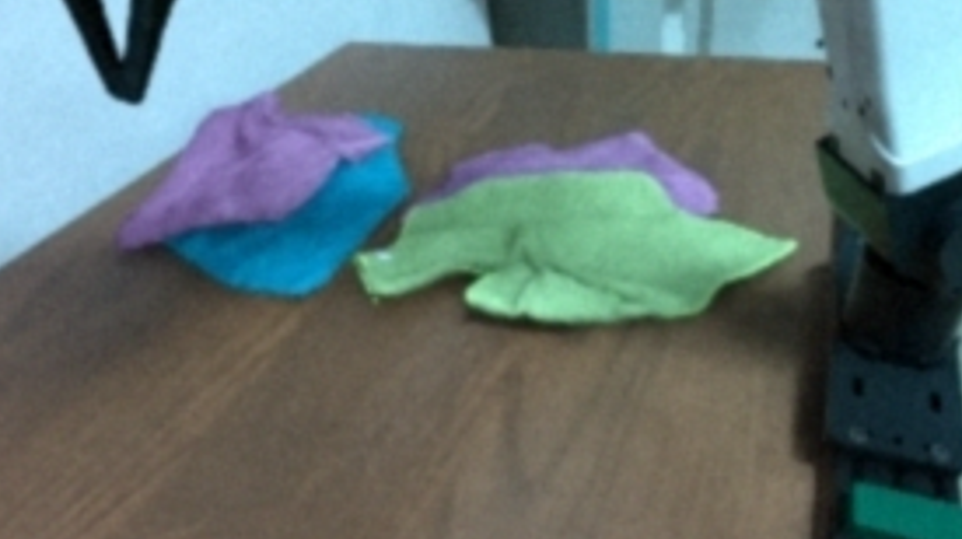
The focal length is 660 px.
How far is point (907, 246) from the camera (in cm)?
32.4
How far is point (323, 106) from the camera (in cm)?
86.5
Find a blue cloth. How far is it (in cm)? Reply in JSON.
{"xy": [288, 264], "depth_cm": 57.9}
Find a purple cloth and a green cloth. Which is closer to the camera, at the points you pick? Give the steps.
Purple cloth: at (250, 148), depth: about 70.8 cm
Green cloth: at (582, 274), depth: about 49.9 cm
Depths: 49.9 < 70.8
Closer: green cloth
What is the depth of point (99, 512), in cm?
40.3
